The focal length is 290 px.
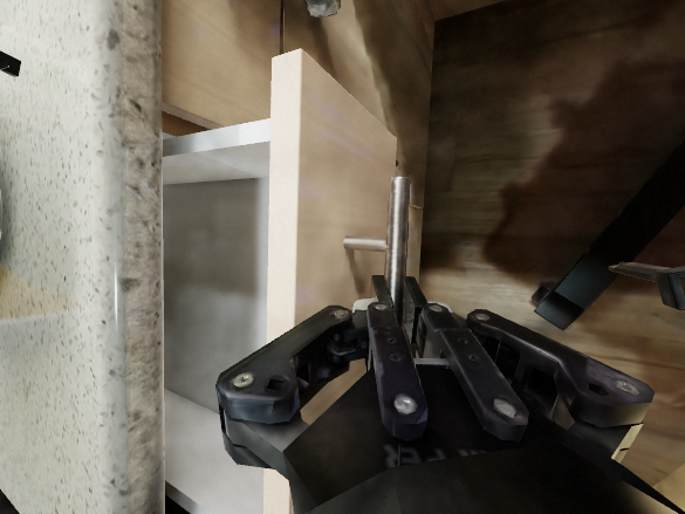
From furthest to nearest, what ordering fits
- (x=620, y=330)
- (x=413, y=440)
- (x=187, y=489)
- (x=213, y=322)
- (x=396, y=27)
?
(x=620, y=330), (x=396, y=27), (x=213, y=322), (x=187, y=489), (x=413, y=440)

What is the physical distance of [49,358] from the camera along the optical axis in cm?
19.3

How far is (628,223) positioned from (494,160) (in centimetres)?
34.2

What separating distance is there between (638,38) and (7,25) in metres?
1.079

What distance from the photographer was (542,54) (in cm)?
74.9

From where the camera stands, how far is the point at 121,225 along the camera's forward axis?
0.158 metres

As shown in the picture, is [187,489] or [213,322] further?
[213,322]

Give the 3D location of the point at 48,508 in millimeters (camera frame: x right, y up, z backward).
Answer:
(-200, -173, -207)

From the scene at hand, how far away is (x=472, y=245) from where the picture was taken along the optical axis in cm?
85.0

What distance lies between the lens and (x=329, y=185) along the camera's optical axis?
0.521 feet

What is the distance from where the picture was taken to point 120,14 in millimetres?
151

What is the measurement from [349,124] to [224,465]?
0.934ft

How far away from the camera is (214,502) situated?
0.214 meters

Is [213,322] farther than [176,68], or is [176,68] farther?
[213,322]

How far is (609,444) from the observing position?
75 millimetres

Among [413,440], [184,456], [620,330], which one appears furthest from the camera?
[620,330]

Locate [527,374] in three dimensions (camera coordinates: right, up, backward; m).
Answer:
(0.069, -0.044, -0.105)

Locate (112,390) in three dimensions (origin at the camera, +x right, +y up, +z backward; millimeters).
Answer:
(-123, -72, -163)

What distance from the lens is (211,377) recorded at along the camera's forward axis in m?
0.322

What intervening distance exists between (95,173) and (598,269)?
0.865 m

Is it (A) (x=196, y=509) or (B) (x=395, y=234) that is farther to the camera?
(A) (x=196, y=509)

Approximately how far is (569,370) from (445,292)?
2.777 feet

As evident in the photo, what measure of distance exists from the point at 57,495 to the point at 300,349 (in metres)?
0.234
